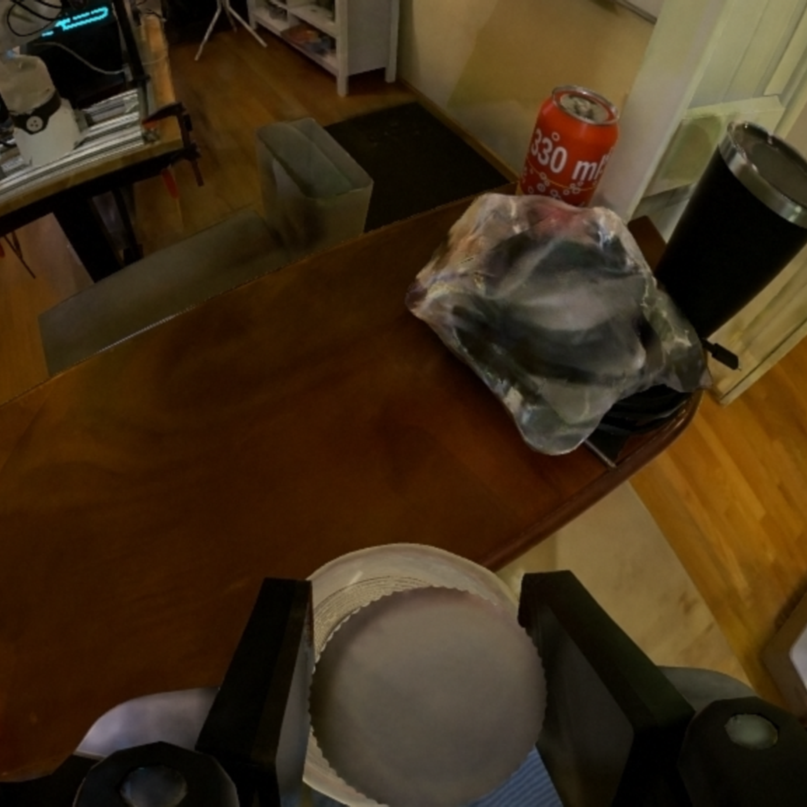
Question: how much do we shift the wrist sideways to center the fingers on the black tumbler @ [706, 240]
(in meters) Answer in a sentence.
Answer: The lateral shift required before the jaws line up with the black tumbler @ [706, 240] is 0.221 meters to the right.

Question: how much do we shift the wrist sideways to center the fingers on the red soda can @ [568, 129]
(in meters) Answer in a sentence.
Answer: The lateral shift required before the jaws line up with the red soda can @ [568, 129] is 0.141 meters to the right.

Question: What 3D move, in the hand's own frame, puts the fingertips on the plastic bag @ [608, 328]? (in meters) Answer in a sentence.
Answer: Measured from the fingertips in the gripper frame, the plastic bag @ [608, 328] lies 0.138 meters to the right, 0.056 meters up and 0.213 meters forward.

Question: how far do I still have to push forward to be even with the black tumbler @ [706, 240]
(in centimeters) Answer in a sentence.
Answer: The gripper's remaining advance to be level with the black tumbler @ [706, 240] is 21.9 centimeters.

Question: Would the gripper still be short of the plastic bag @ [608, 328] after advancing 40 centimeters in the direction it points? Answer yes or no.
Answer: No.

